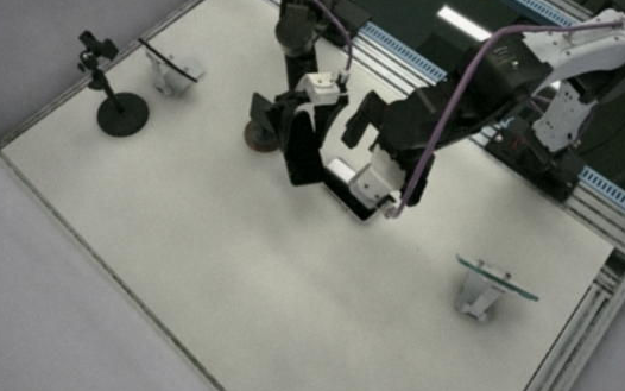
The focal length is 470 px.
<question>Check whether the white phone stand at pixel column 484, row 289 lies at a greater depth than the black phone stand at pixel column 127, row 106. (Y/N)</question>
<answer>N</answer>
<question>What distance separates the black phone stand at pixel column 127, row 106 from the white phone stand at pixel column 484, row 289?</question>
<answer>Approx. 85.1 centimetres</answer>
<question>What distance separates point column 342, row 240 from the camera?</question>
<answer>Approx. 94.7 centimetres</answer>
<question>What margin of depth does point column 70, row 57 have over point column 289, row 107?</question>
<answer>Approx. 29.4 centimetres</answer>
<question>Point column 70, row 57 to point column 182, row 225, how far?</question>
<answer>Approx. 47.7 centimetres</answer>
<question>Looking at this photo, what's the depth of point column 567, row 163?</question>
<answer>Approx. 102.0 centimetres</answer>
